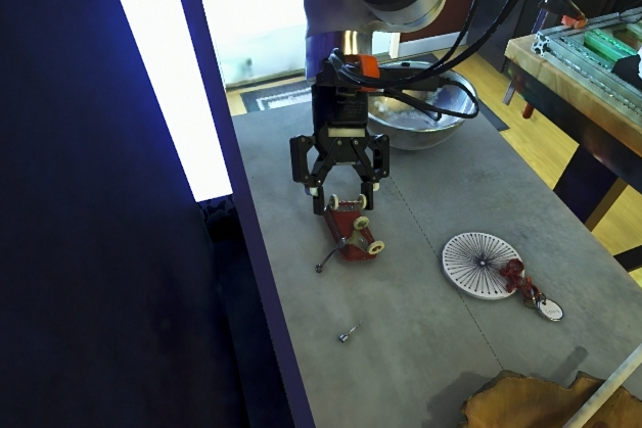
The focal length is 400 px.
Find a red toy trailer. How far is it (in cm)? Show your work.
Location: (363, 246)
Edges: (333, 195), (350, 261)
Size in the image = √((350 − 333)² + (261 − 195)²) = 68 px
Physical size ≈ 9.2 cm
Distance = focal length × physical size ÷ size in the image = 400 × 9.2 ÷ 68 = 54.1 cm
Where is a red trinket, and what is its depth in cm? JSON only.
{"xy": [532, 300], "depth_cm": 49.7}
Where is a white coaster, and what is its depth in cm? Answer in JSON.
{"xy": [475, 264], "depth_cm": 52.7}
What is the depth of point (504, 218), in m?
0.585
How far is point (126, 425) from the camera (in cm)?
30.1
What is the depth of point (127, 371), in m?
0.332
